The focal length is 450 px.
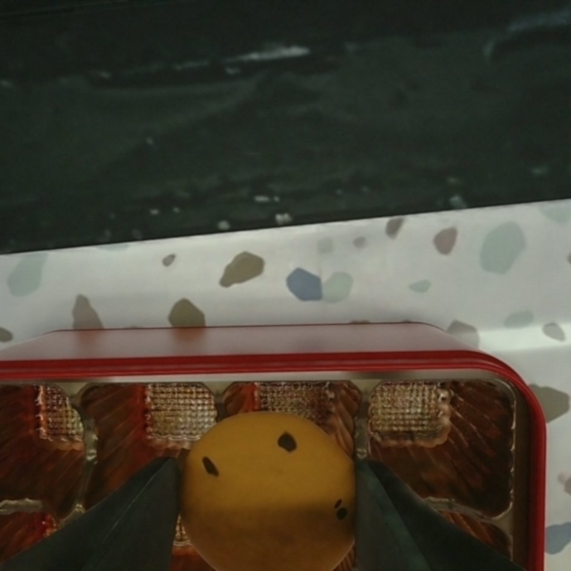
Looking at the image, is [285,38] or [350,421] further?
[285,38]

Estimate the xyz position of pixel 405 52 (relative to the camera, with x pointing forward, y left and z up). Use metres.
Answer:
(0.169, -0.045, 0.088)

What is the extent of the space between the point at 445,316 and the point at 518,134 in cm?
7.5

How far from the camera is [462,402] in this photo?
159 millimetres

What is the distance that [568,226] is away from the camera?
0.175 m

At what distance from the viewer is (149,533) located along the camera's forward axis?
8.2cm

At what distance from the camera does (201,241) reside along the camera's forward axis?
0.179m

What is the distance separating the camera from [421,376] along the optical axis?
12.9cm

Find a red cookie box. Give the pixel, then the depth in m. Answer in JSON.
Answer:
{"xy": [269, 346], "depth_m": 0.139}

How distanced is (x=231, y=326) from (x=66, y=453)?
0.078 meters

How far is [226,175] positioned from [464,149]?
3.62 inches

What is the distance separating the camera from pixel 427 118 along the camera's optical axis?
0.560 feet

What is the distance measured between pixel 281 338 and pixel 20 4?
0.158 metres

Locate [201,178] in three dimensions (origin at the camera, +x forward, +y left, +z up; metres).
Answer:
(0.174, 0.033, 0.042)

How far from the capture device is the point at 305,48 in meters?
0.170

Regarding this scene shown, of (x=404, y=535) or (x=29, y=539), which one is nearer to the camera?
(x=404, y=535)

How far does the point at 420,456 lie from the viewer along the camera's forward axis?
0.164m

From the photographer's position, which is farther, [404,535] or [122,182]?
[122,182]
